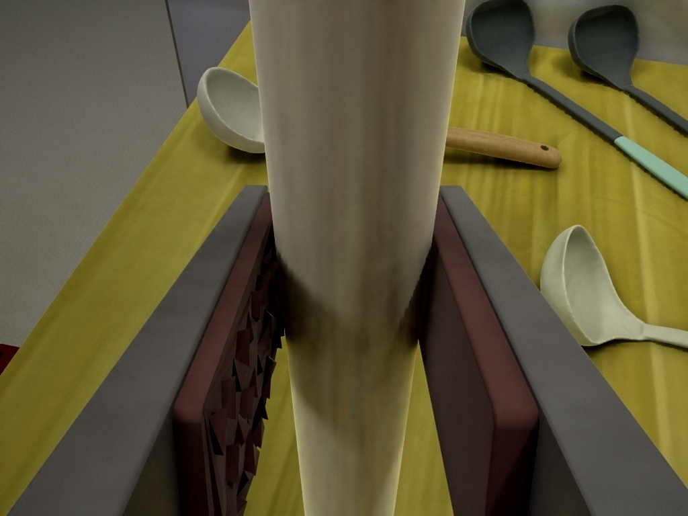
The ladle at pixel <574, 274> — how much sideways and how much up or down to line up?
161 mm right, 147 mm down
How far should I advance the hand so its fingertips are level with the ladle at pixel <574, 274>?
around 333 mm
